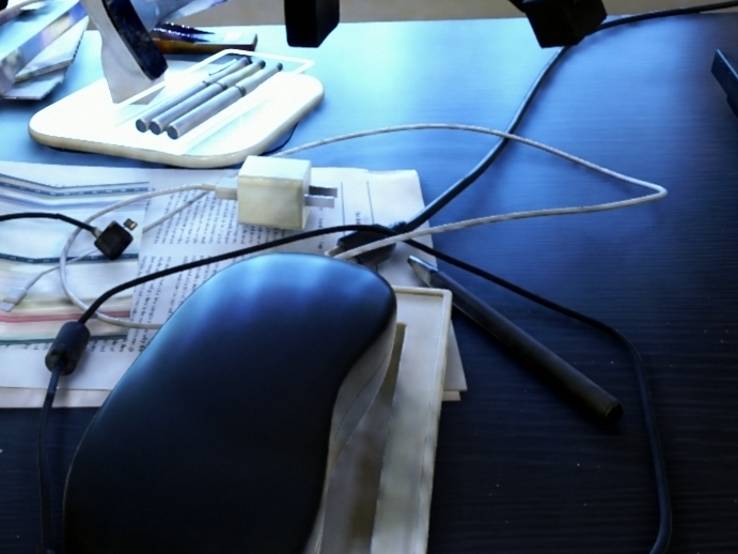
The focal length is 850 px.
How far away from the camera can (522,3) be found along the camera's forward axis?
7.7 centimetres

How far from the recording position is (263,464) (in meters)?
0.231

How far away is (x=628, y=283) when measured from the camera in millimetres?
419

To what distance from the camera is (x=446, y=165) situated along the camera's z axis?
21.09 inches

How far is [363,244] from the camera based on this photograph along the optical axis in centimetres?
42.2

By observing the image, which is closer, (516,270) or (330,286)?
(330,286)

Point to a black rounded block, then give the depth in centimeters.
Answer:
[247,357], 26.6 centimeters

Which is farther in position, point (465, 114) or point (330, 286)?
point (465, 114)

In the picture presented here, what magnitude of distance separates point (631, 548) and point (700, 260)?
0.199m

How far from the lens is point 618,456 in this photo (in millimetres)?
318

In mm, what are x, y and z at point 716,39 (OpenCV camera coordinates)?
(299, -206, 758)

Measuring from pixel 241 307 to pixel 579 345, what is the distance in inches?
6.28

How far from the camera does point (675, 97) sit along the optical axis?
2.084ft

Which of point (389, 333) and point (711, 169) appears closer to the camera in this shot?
point (389, 333)

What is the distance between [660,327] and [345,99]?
12.88 inches

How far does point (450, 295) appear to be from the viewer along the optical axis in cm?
36.8

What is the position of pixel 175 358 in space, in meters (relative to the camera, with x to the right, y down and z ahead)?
(-0.061, 0.026, 0.265)

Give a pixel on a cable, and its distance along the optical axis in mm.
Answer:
(362, 248), 404 mm

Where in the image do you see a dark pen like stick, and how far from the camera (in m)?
(468, 306), 0.386 m

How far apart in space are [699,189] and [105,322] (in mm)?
341

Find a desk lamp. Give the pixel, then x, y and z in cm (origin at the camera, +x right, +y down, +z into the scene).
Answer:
(62,127), at (-20.7, -10.1, 56.3)
